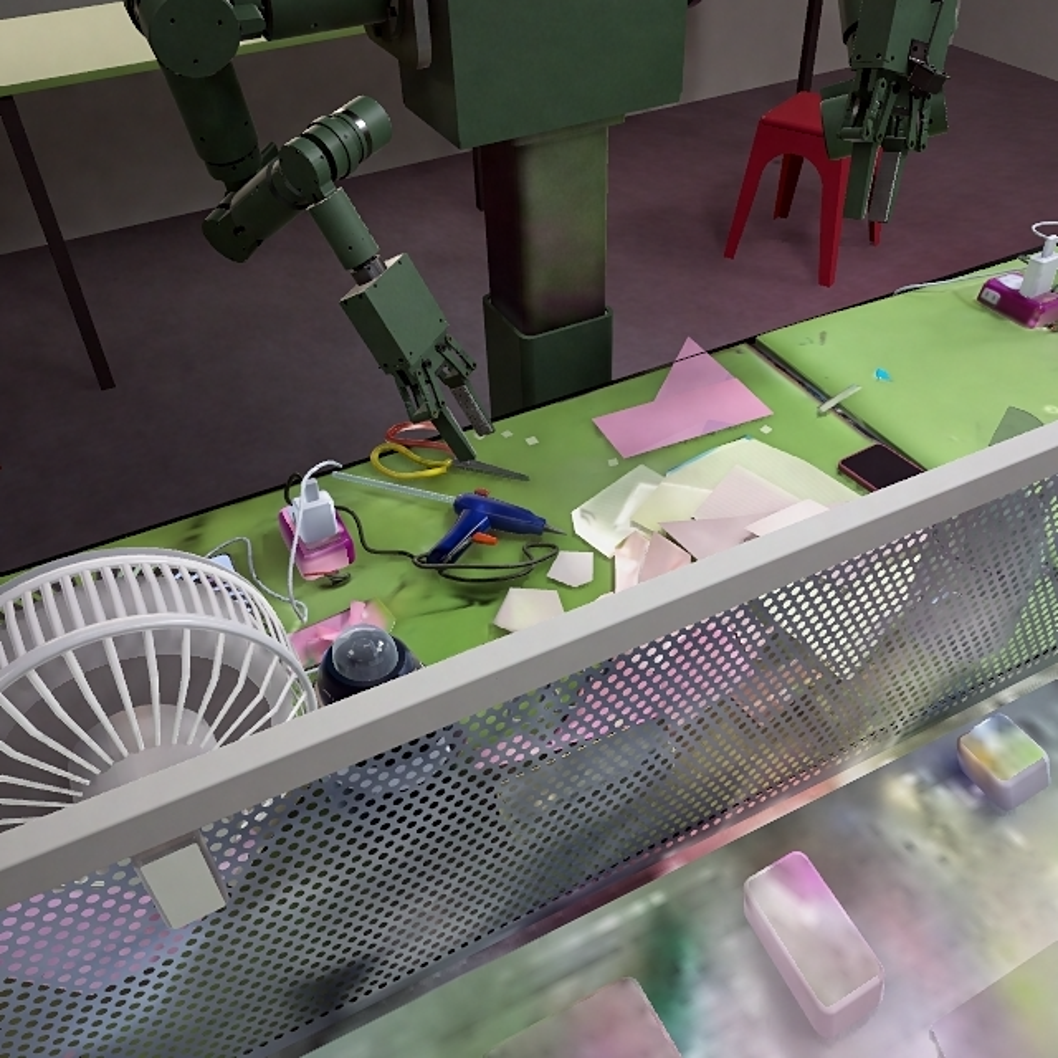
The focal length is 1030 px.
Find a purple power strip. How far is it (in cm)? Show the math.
Pixel: (336, 548)
Endpoints: (297, 566), (351, 539)
Span in the image = √((351 - 297)² + (566 - 539)²) = 60 px
Physical span ≈ 6.3 cm
Distance from the camera = focal length × physical span / span in the image = 1030 × 6.3 / 60 = 108.2 cm
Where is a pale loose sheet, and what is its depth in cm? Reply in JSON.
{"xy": [602, 514], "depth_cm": 114.4}
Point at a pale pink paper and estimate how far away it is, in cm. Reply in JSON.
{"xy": [734, 503], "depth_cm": 112.9}
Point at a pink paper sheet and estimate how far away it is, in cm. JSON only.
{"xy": [716, 399], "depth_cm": 130.5}
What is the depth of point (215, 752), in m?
0.52
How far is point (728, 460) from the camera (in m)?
1.20
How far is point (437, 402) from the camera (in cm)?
113.0
